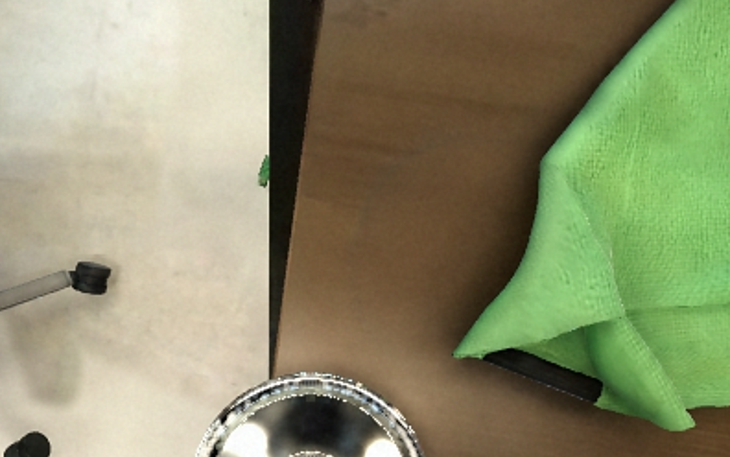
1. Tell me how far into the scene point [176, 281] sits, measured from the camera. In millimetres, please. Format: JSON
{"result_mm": 831}
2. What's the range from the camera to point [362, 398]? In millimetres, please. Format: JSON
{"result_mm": 174}
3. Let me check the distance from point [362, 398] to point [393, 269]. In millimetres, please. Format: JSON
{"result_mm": 54}
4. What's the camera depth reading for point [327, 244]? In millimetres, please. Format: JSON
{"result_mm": 179}
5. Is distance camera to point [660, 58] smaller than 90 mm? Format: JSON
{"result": false}
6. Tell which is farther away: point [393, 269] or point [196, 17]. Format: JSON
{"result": "point [196, 17]"}
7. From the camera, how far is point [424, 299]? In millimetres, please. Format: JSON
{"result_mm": 184}
